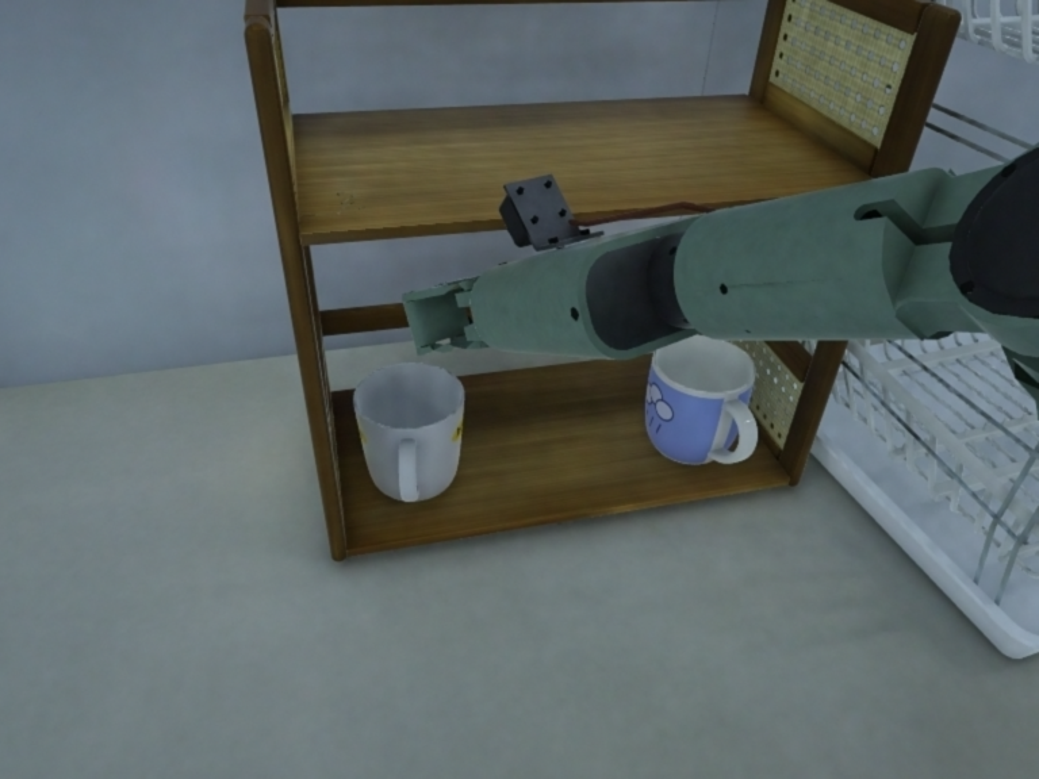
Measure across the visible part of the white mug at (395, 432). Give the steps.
Actual span ~ 7.6 cm
Opposite edges: (359, 432), (461, 432)
Span in pixels = 461 - 359 = 102 px
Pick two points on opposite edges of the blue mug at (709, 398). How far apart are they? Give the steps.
Actual span ~ 8.5 cm
Opposite edges: (645, 400), (749, 398)
Span in pixels = sqrt((749 - 645)**2 + (400 - 398)**2) = 104 px
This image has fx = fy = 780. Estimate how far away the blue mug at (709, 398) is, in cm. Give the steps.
Depth = focal length * actual span / span in pixels = 780 * 8.5 / 104 = 63.8 cm
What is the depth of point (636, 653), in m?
0.542
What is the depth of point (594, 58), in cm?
70.8
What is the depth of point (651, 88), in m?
0.738
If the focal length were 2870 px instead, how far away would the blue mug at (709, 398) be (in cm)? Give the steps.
Depth = focal length * actual span / span in pixels = 2870 * 8.5 / 104 = 234.6 cm
